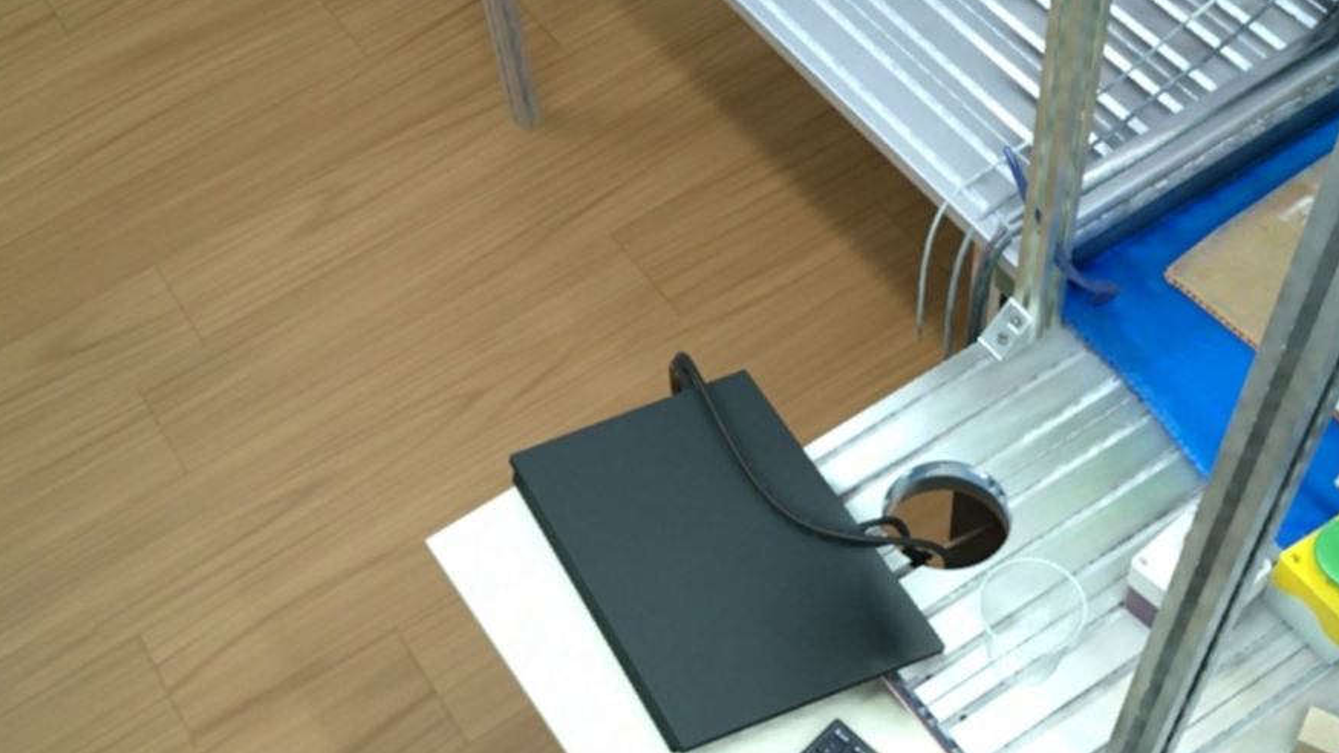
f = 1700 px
Q1. Does a 0.1 m opening suffice to grasp the clear plastic cup across its width? (yes/no)
A1. yes

Q2. From this vantage point, how far off is the clear plastic cup?
A2. 1.28 m

